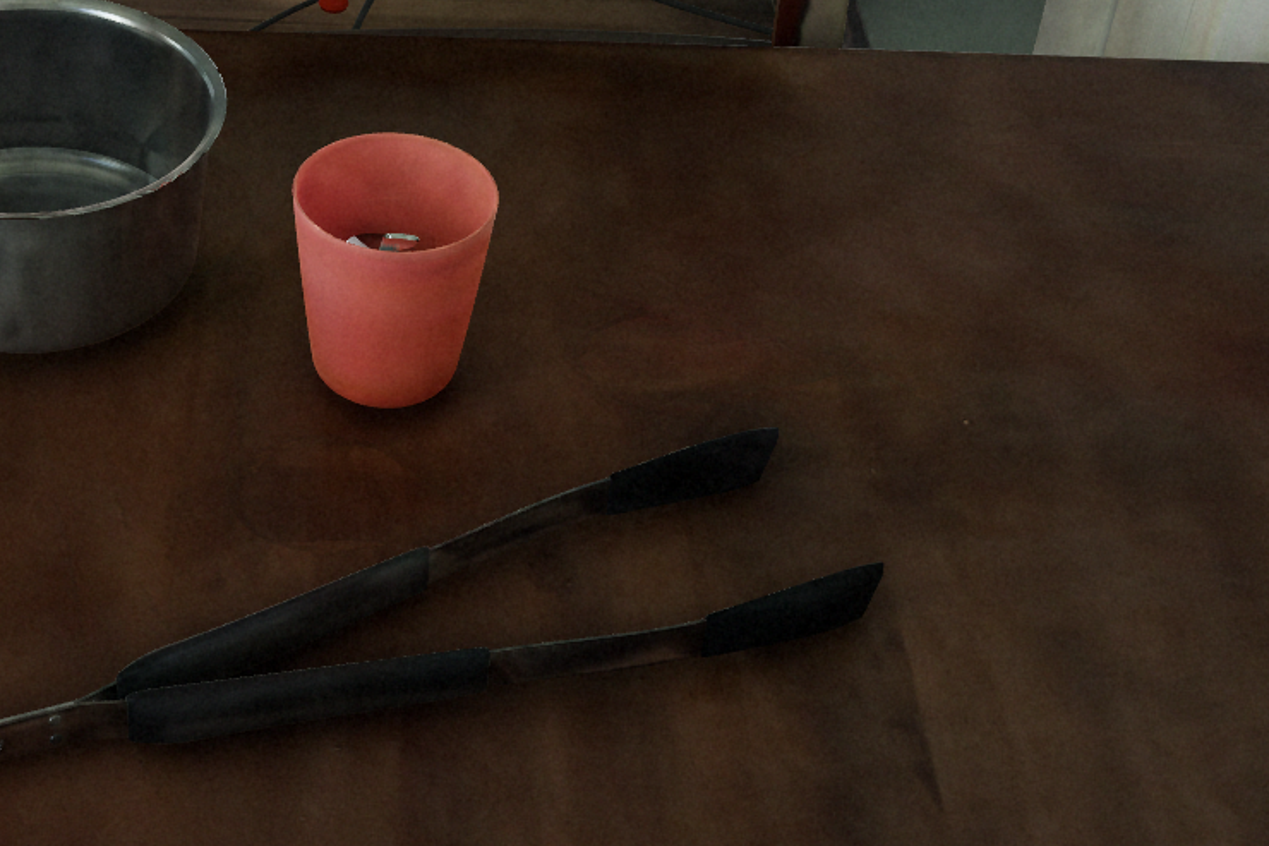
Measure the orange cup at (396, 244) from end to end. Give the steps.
Physical size ≈ 10.4 cm
Edges: (396, 134), (396, 408)
Size in the image = 408 - 134 = 274 px
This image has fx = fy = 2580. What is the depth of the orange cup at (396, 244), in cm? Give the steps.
Distance from the camera = focal length × physical size / size in the image = 2580 × 10.4 / 274 = 97.9 cm
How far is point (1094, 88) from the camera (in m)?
1.189
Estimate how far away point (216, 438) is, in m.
0.974
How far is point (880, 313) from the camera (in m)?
1.052
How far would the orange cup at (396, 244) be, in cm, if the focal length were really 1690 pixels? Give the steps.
Distance from the camera = focal length × physical size / size in the image = 1690 × 10.4 / 274 = 64.1 cm
